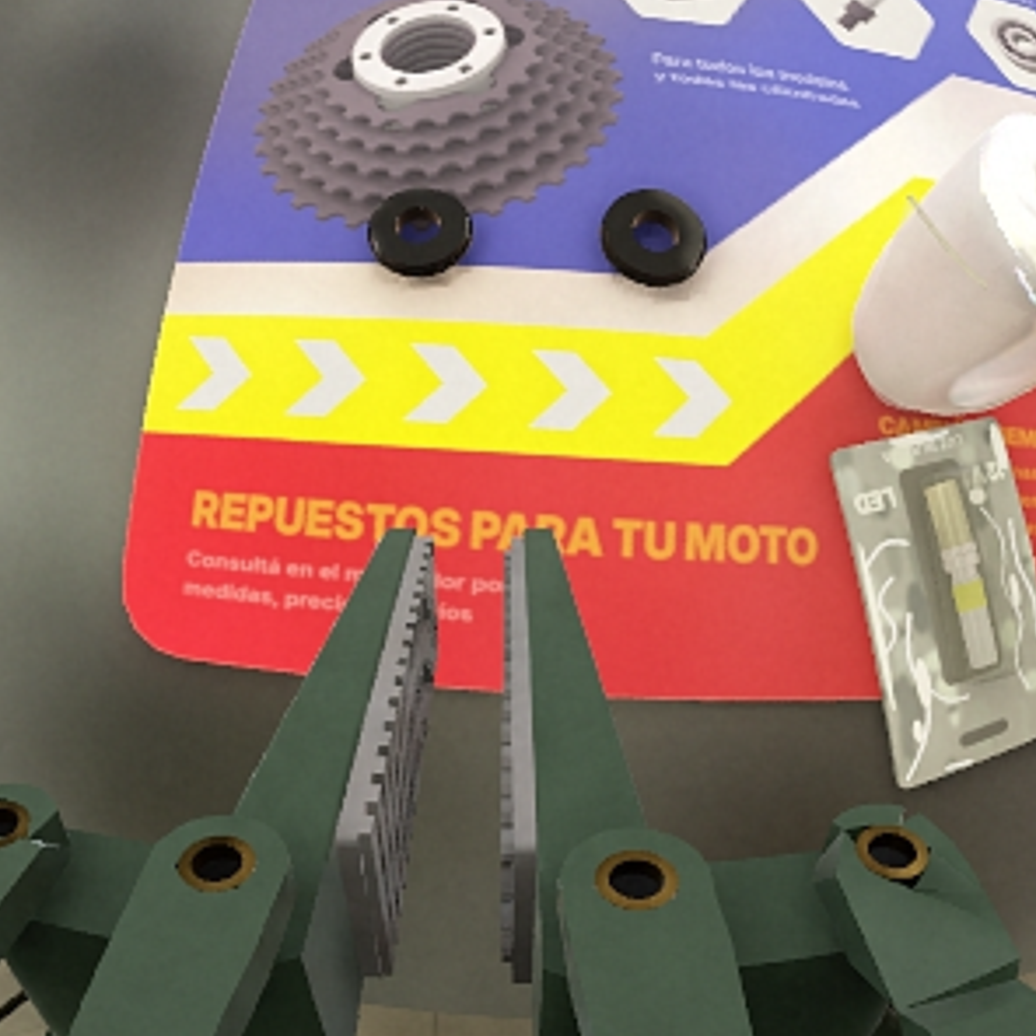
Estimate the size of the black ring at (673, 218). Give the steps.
Physical size ≈ 4.3 cm
Opposite edges: (598, 238), (707, 238)
Apparent size = 707 − 598 = 109 px
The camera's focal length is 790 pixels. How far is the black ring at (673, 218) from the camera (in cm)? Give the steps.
Distance from the camera = focal length × physical size / apparent size = 790 × 4.3 / 109 = 31.2 cm
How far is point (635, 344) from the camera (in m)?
0.296
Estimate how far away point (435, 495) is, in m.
0.284
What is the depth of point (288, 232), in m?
0.309
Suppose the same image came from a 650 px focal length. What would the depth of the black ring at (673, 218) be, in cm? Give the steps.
Distance from the camera = focal length × physical size / apparent size = 650 × 4.3 / 109 = 25.6 cm
